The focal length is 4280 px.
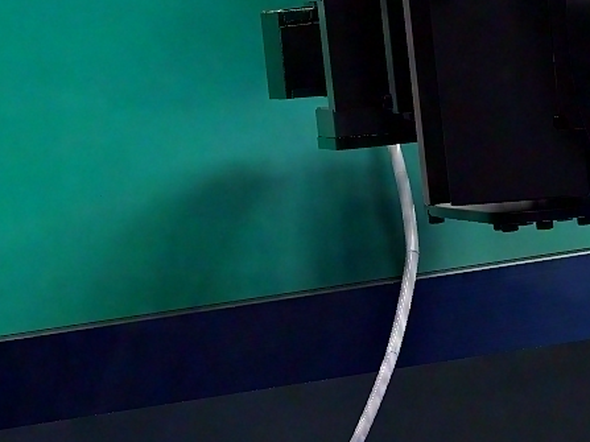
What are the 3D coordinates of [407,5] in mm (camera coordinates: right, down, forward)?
(30, -58, 1157)

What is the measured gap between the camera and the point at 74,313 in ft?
4.294

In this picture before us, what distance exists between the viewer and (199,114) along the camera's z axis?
1385mm

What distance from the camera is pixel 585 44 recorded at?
1049 millimetres

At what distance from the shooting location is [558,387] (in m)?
2.407

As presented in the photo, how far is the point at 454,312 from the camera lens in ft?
4.377

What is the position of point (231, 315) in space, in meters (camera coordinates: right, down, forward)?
(-0.019, 0.029, 1.314)

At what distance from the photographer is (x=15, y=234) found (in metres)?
1.338

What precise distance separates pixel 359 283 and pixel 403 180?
0.042 meters

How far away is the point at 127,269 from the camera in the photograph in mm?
1325

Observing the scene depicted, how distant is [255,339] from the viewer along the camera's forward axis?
1322mm

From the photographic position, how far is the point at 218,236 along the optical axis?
133.7cm

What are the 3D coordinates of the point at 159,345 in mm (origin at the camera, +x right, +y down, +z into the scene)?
(-42, 38, 1314)
